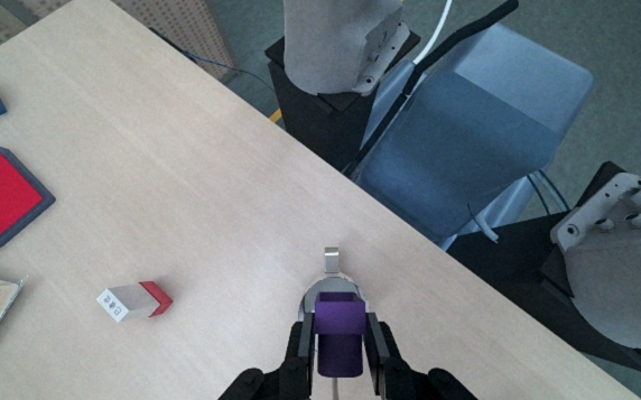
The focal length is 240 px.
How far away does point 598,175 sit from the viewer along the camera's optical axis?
1.067ft

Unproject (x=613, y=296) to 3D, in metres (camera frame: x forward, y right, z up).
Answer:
(0.251, 0.311, -0.101)

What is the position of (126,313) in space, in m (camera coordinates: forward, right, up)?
(0.235, -0.182, -0.105)

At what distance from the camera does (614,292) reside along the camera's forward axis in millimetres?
250

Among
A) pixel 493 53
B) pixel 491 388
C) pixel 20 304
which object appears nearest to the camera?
pixel 491 388

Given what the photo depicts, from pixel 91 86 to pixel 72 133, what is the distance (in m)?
0.084

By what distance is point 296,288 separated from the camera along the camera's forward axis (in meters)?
0.299

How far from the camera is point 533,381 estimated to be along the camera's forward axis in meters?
0.269

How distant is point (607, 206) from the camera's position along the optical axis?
1.011 ft

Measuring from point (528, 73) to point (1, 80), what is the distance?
2.680ft

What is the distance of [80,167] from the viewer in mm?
346

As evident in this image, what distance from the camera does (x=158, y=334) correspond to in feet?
0.949

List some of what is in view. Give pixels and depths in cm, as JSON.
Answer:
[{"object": "purple toy block", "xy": [338, 332], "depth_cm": 14.8}]

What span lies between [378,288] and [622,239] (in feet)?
0.865

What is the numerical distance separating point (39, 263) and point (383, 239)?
1.423 ft

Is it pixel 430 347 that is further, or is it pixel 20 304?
pixel 20 304

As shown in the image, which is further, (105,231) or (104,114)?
(104,114)

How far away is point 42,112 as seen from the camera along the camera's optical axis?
371 millimetres
